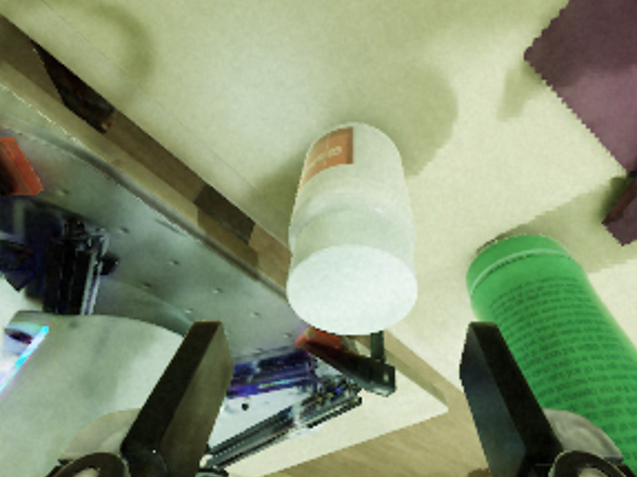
Prompt: From where the camera stands, is pixel (x=316, y=409) or pixel (x=298, y=220) closer?
(a) pixel (x=316, y=409)
(b) pixel (x=298, y=220)
Response: (b) pixel (x=298, y=220)

Prompt: Depth of pixel (x=449, y=194) from the viewer?
(a) 4.8 inches
(b) 18.0 inches
(c) 7.4 inches
(d) 11.5 inches
Response: (c) 7.4 inches

Prompt: Which one's further back, the white pill bottle at (x=362, y=178) or pixel (x=123, y=440)?
(a) pixel (x=123, y=440)
(b) the white pill bottle at (x=362, y=178)
Response: (b) the white pill bottle at (x=362, y=178)

Prompt: distance camera pixel (x=593, y=380)
(a) 4.8 inches
(b) 8.1 inches
Response: (a) 4.8 inches

Prompt: 10 inches — is pixel (x=76, y=65) closer than that to the camera?
(a) No
(b) Yes
Response: (b) Yes

Prompt: How far does the camera sit from pixel (x=14, y=109)?
(a) 3.3 inches
(b) 2.0 inches
(c) 5.4 inches
(d) 8.9 inches
Response: (d) 8.9 inches

